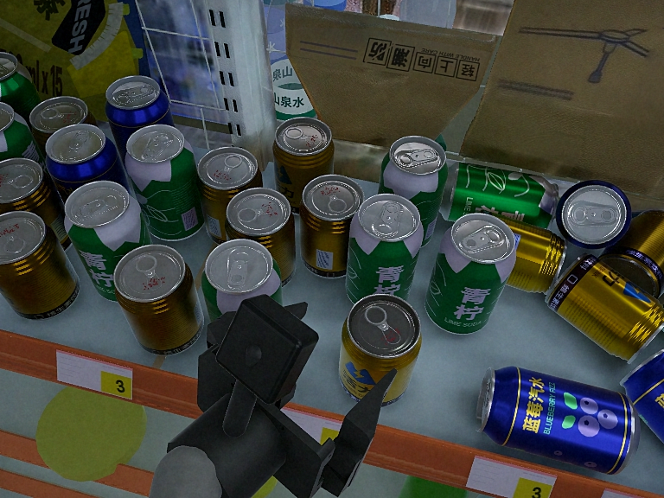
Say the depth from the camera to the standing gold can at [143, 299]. 464 mm
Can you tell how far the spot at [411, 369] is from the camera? 474 mm
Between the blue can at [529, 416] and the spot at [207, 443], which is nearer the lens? The spot at [207, 443]
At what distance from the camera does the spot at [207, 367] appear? 363 mm
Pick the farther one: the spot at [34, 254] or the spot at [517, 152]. The spot at [517, 152]
